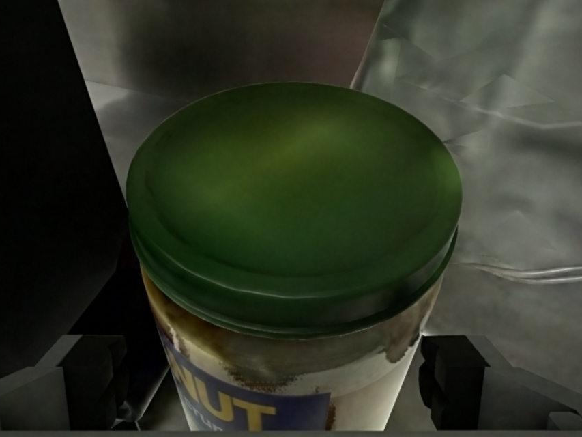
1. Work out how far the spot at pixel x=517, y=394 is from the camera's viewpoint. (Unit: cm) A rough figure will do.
10cm
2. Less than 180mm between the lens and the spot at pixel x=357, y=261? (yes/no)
Yes
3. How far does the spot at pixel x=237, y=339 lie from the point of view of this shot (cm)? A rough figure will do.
10cm
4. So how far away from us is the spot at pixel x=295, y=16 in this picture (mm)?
288mm
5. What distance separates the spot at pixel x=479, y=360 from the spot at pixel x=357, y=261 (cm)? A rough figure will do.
4cm
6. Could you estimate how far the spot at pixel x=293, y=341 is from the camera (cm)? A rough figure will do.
10cm
